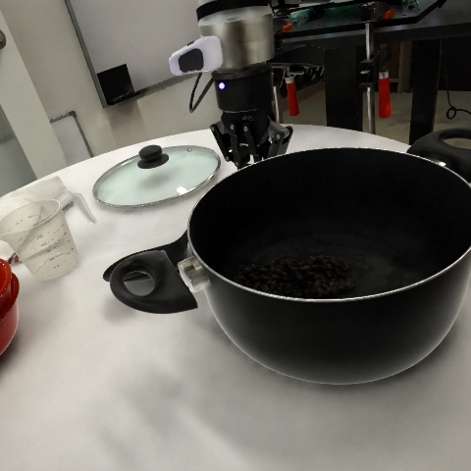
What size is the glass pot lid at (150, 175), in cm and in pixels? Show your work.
Physical span ≈ 24.5 cm
Edges: (92, 193), (219, 156)
Span in pixels = sqrt((219 - 92)^2 + (193 - 156)^2) = 132 px
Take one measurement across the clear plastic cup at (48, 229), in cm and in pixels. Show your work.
Physical span ≈ 11.7 cm
Edges: (21, 260), (81, 195)
Span in pixels = sqrt((81 - 21)^2 + (260 - 195)^2) = 88 px
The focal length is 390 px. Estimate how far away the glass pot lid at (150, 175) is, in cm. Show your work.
Distance = focal length * physical span / span in pixels = 390 * 24.5 / 132 = 72.4 cm
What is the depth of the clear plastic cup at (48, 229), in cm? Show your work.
Distance = focal length * physical span / span in pixels = 390 * 11.7 / 88 = 51.9 cm
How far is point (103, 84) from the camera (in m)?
2.080
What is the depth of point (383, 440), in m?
0.272
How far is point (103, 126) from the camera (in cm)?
216.8
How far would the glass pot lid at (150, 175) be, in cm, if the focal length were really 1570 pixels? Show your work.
Distance = focal length * physical span / span in pixels = 1570 * 24.5 / 132 = 291.4 cm
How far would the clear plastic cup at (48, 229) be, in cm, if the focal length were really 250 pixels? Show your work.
Distance = focal length * physical span / span in pixels = 250 * 11.7 / 88 = 33.2 cm
